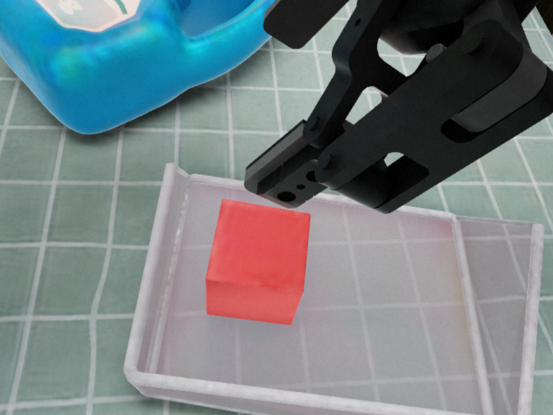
Between the point at 13,230 and the red cube at 251,256, the distance is 6.1 inches.
Between the point at 252,248 and the point at 376,174, the distance is 5.4 inches.
Between the point at 6,131 and the point at 154,72, the distance is 4.4 inches.
Between the point at 390,34 and the point at 137,273, the distance is 8.5 inches.
